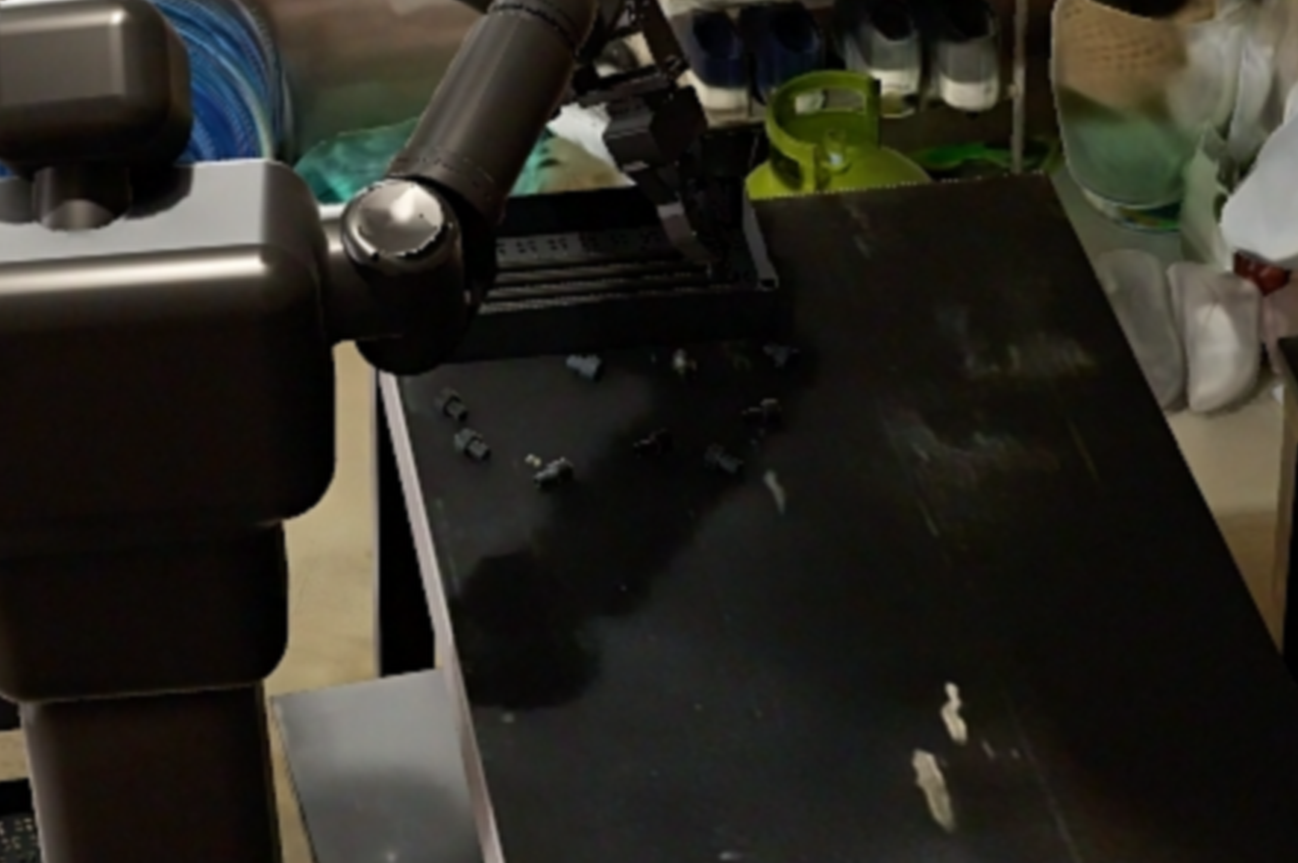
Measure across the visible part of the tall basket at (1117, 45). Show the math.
True span ≈ 23.7 cm
Edge pixels: (1051, 44), (1244, 21)
Span in the image = √((1244 − 1051)² + (44 − 21)²) = 194 px
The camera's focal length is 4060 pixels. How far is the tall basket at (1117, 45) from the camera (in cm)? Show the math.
Distance = focal length × true span ÷ span in the image = 4060 × 23.7 ÷ 194 = 496.0 cm
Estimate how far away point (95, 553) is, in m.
2.967
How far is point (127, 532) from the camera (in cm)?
294.5
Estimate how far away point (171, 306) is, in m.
2.846
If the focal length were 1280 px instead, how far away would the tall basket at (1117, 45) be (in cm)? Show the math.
Distance = focal length × true span ÷ span in the image = 1280 × 23.7 ÷ 194 = 156.4 cm
